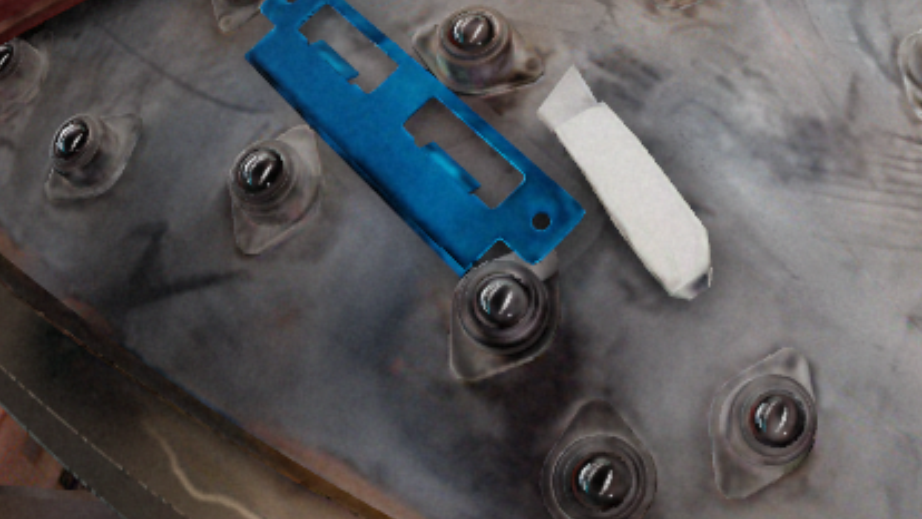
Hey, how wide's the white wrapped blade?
about 21 mm
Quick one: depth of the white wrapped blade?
about 224 mm
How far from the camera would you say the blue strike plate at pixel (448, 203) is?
about 219 mm
